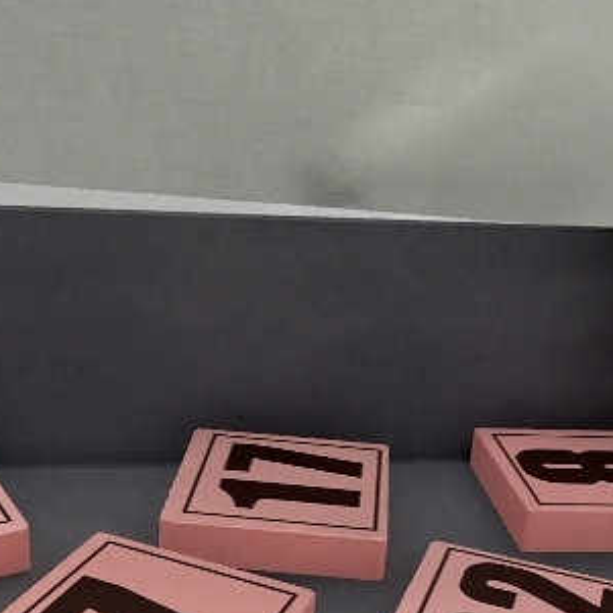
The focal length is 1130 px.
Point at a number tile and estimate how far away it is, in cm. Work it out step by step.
Pixel: (290, 487)
Opposite edges: (169, 494), (386, 513)
Apparent span = √((386 - 169)² + (513 - 494)²) = 218 px
Real span ≈ 3.0 cm
Distance = focal length · real span / apparent span = 1130 · 3.0 / 218 = 15.6 cm
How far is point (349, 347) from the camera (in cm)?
17.9
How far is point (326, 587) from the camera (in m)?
0.147
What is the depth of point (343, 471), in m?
0.164
